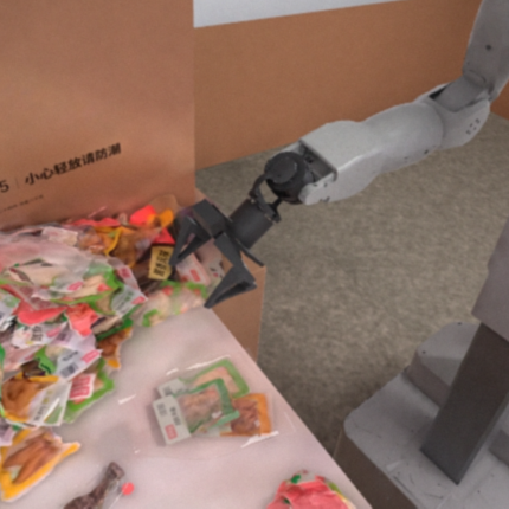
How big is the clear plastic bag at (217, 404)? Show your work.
True size ~ 24.6 cm
Edges: (125, 435), (271, 387)
Size in pixels = sqrt((271 - 125)**2 + (435 - 387)**2) = 154 px
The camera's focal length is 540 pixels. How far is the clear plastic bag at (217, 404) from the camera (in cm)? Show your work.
Distance from the camera = focal length * true size / size in pixels = 540 * 24.6 / 154 = 86.3 cm
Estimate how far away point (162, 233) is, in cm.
118.2
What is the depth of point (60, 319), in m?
0.906
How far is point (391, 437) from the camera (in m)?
1.436
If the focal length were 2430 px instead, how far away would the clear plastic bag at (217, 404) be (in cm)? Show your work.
Distance from the camera = focal length * true size / size in pixels = 2430 * 24.6 / 154 = 388.2 cm
